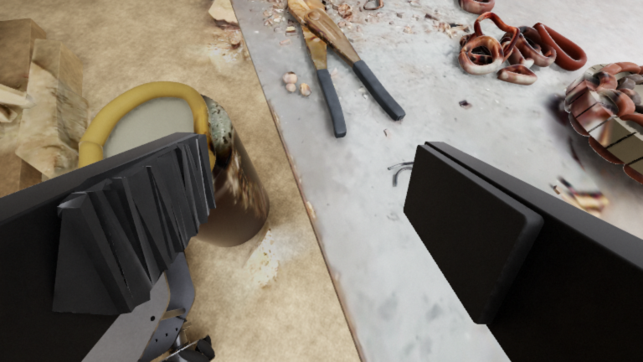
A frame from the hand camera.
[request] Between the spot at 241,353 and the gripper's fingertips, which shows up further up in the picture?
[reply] The gripper's fingertips are further up in the picture.
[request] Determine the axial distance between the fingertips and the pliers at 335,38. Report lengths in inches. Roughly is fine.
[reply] The pliers: 9 inches.
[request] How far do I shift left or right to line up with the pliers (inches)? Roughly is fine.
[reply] 1 inch to the right, approximately.
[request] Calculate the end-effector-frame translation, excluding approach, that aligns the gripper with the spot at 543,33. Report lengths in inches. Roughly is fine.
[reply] Move the gripper 10 inches to the right and 3 inches up.
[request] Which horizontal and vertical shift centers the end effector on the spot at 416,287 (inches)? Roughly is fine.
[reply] About 3 inches to the right and 4 inches down.
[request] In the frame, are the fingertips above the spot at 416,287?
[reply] Yes.
